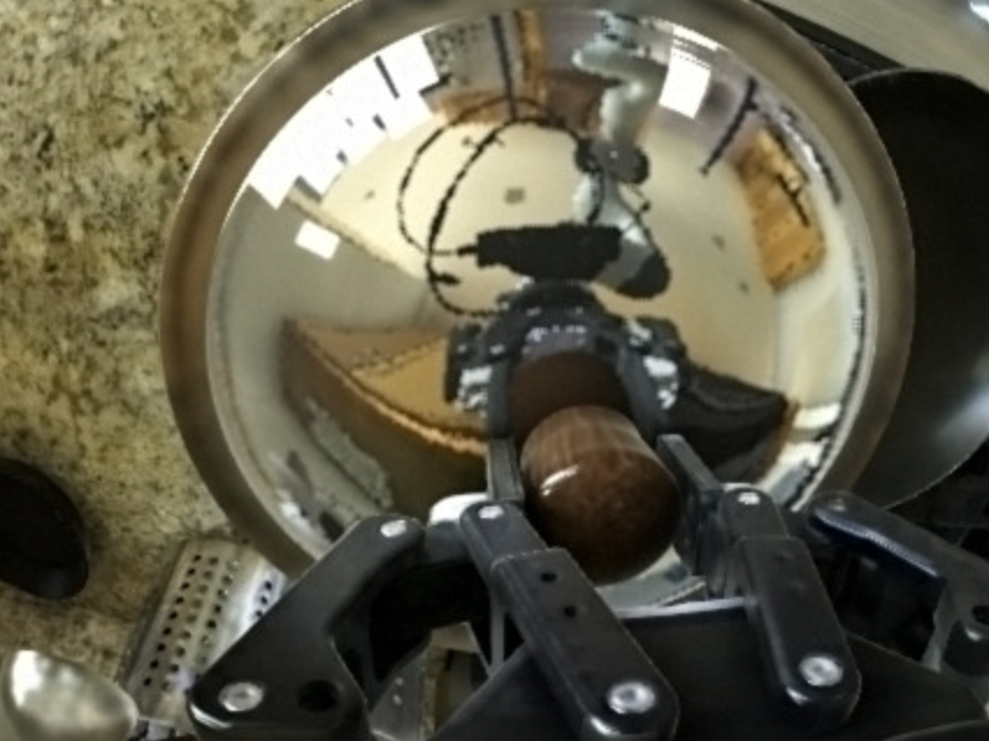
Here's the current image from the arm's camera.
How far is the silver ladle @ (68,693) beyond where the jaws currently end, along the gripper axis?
1.6 in.

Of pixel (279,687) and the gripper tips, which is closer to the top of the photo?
The gripper tips.

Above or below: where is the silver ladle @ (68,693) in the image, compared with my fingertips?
Below.

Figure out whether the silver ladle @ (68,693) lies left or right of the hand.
Left.

